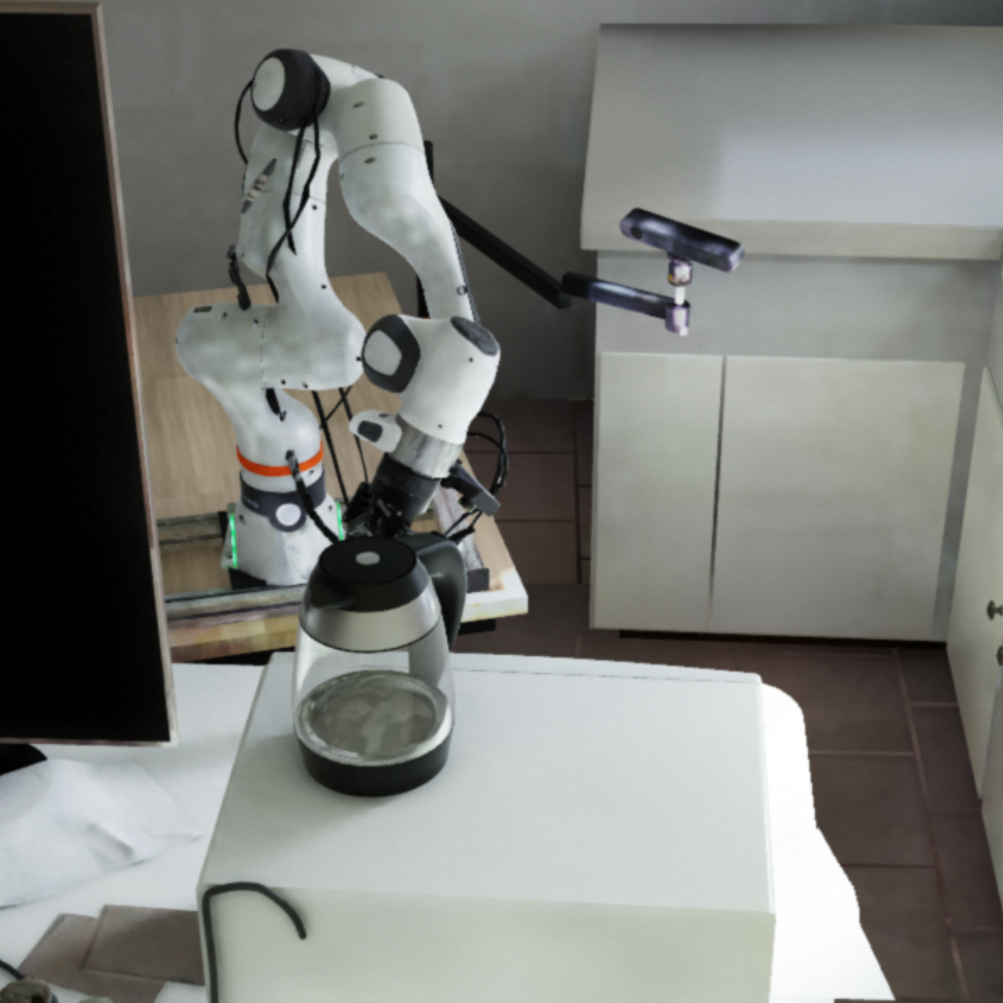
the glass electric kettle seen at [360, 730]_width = 0.15 m.
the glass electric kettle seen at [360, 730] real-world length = 0.24 m.
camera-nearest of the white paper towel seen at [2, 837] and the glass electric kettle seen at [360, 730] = The glass electric kettle.
